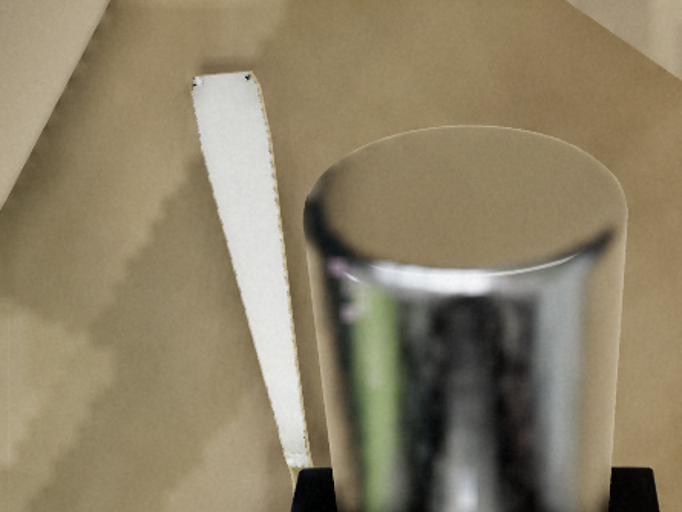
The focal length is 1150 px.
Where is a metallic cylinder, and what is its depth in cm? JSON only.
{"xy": [497, 451], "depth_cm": 10.6}
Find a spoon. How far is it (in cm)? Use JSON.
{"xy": [259, 233], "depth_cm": 23.0}
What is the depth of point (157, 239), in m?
0.238
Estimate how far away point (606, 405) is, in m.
0.113
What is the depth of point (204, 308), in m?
0.248
